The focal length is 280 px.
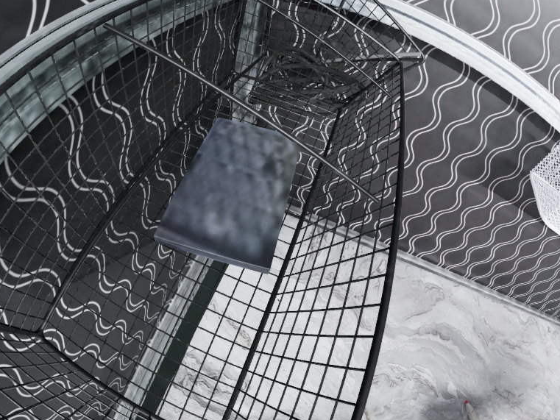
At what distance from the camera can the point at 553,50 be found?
0.577 ft

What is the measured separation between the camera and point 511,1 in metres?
0.166

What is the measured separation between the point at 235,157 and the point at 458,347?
529mm

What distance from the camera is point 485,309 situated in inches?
18.42

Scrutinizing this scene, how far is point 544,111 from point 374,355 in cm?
33.5

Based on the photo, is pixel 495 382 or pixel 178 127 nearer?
pixel 178 127

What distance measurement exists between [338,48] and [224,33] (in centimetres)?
13.8

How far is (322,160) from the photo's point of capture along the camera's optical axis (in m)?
0.122

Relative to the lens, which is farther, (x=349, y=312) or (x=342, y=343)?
(x=349, y=312)

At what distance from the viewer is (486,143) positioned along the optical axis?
1.034 ft

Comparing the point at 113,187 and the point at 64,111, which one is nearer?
the point at 64,111

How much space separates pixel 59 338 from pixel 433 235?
58.4 centimetres

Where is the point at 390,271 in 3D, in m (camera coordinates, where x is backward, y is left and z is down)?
(-0.093, -0.039, 0.022)

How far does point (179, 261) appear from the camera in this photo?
1.380 feet

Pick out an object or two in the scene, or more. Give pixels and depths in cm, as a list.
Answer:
- dark grey box (216, 219): 16.9 cm
- black wire basket (57, 46): 6.8 cm
- white wire basket (553, 226): 19.9 cm

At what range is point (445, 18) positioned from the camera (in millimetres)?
222

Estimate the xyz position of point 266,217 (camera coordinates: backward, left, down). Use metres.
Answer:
(-0.176, 0.009, 0.005)

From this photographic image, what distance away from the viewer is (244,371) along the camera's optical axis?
0.131 metres
